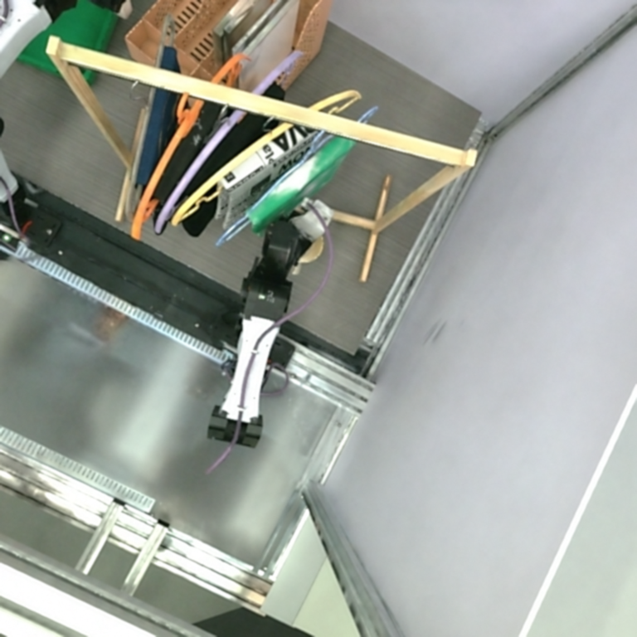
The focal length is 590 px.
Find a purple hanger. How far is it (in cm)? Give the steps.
Pixel: (202, 158)
Opposite edges: (155, 230), (229, 117)
Size in pixels = sqrt((229 - 155)^2 + (230 - 117)^2) = 135 px
Real size: about 23.5 cm
Depth = focal length * real size / size in pixels = 590 * 23.5 / 135 = 102.7 cm
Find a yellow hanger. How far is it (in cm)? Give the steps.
Pixel: (228, 167)
Opposite edges: (171, 222), (271, 130)
Size in pixels = sqrt((271 - 171)^2 + (222 - 130)^2) = 136 px
Real size: about 23.8 cm
Depth = focal length * real size / size in pixels = 590 * 23.8 / 136 = 103.2 cm
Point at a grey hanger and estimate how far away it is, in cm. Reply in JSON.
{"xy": [134, 171], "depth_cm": 91.8}
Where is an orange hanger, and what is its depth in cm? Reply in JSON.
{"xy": [183, 123], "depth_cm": 92.9}
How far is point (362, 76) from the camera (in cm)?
146.9
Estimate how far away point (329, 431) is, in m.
1.412
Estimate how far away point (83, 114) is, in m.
1.373
